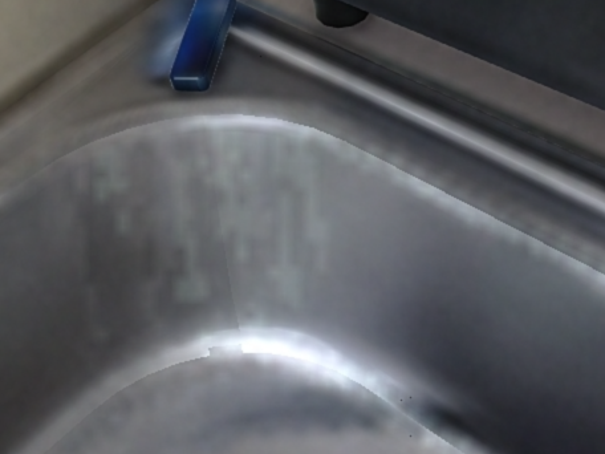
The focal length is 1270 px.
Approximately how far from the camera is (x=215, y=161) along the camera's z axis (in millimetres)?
566

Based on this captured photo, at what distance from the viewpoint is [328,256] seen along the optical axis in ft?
1.884

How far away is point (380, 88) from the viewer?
54.2cm

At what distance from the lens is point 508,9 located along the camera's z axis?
462 mm

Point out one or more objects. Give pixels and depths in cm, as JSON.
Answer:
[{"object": "blue rounded block", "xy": [206, 25], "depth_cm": 57.1}]

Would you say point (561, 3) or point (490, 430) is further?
point (490, 430)

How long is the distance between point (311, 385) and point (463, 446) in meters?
0.081

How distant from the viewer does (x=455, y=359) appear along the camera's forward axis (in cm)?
54.7

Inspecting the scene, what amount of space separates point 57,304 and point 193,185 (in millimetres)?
83

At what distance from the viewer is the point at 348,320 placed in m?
0.588

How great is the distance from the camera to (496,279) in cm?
50.5

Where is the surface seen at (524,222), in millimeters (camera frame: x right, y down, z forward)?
(82, -2, 484)

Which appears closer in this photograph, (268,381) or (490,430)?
(490,430)

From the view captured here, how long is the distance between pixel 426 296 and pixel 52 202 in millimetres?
166

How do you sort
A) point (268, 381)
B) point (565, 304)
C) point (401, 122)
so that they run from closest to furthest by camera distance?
point (565, 304) < point (401, 122) < point (268, 381)

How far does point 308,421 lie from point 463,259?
5.27 inches

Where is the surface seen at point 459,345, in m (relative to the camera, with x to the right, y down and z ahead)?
(0.064, 0.049, 0.541)

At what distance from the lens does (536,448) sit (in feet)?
1.769
